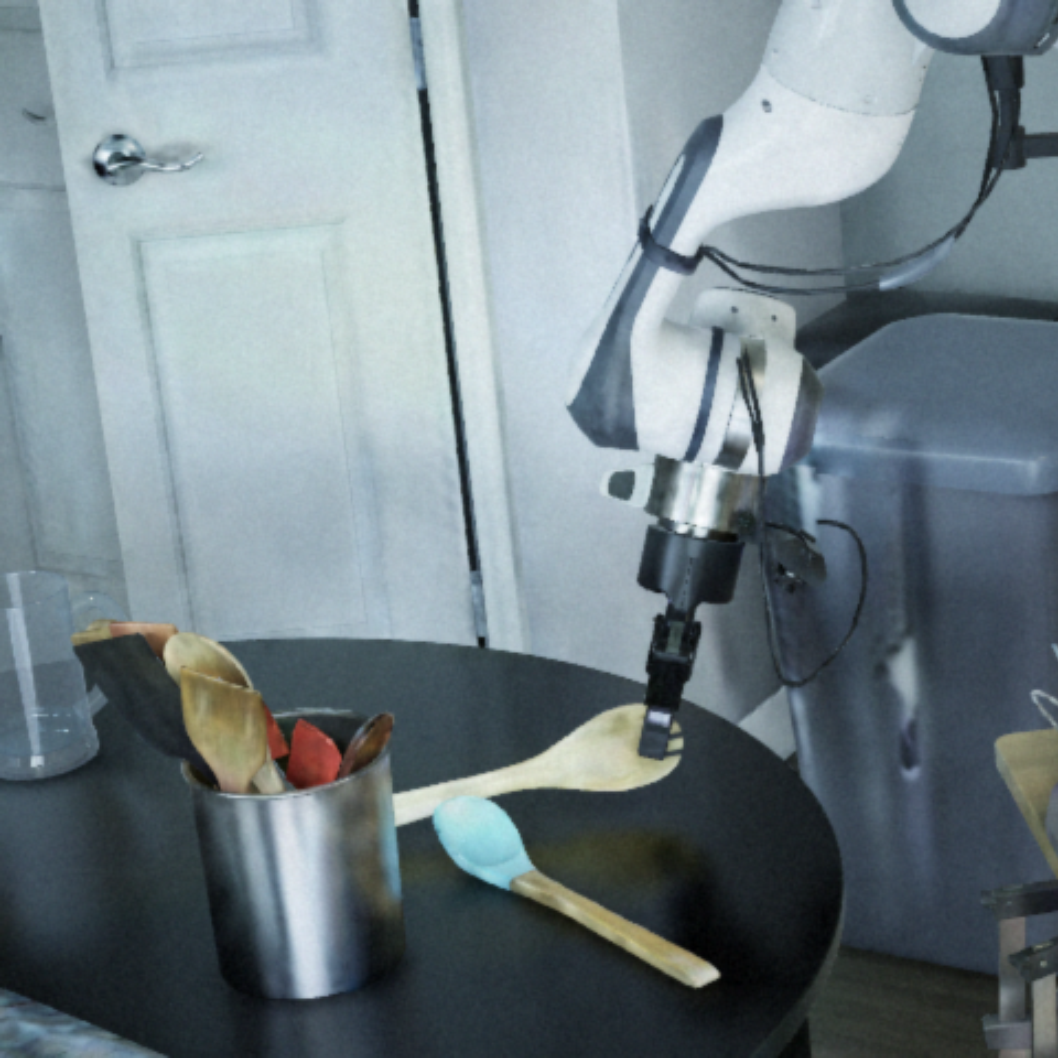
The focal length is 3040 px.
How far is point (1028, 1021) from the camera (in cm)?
215.4
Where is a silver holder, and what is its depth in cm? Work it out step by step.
Pixel: (285, 876)
Opposite edges: (205, 884), (398, 862)
Size in the image = sqrt((398 - 205)^2 + (884 - 862)^2) = 194 px
Real size: about 13.2 cm
Distance from the camera = focal length * real size / size in the image = 3040 * 13.2 / 194 = 206.8 cm
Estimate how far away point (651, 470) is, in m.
2.288
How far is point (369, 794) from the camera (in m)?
2.043
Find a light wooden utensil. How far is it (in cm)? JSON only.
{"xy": [600, 765], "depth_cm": 231.0}
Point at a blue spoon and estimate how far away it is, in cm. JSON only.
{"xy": [508, 867], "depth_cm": 221.1}
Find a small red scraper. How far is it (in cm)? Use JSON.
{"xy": [309, 750], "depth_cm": 200.4}
